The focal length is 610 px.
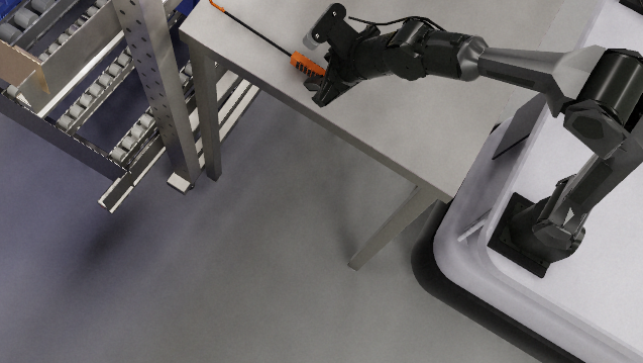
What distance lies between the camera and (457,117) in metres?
1.05

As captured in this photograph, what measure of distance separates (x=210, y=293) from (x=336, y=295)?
356 millimetres

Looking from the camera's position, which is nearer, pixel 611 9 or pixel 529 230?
pixel 529 230

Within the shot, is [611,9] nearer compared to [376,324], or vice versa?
[611,9]

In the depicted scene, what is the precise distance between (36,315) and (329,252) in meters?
0.82

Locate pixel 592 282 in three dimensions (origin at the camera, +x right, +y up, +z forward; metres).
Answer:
(0.457, -0.171, 1.037)

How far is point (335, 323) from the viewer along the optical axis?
170.2 centimetres

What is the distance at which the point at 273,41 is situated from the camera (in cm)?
104.5

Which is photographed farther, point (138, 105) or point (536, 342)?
point (138, 105)

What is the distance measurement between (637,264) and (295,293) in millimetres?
917

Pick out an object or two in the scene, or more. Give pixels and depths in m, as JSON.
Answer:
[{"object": "rod", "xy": [300, 64], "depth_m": 1.017}]

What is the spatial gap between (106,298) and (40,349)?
206 mm

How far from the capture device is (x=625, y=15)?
1.22 metres

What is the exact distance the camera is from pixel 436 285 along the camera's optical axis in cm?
161.6

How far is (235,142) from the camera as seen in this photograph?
72.09 inches

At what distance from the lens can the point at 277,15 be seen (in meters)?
1.06

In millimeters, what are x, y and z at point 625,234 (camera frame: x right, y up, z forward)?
(529, -92, 1073)

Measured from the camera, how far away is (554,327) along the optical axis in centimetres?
149.7
